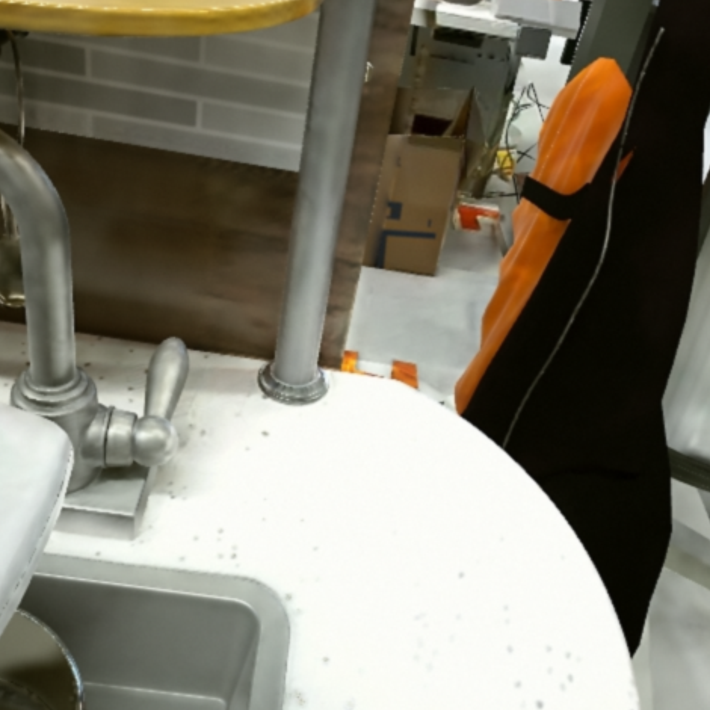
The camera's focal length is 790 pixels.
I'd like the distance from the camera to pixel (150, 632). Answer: Roughly 38.5cm.
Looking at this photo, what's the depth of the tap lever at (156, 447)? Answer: Roughly 38.2cm.
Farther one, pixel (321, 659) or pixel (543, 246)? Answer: Pixel (543, 246).
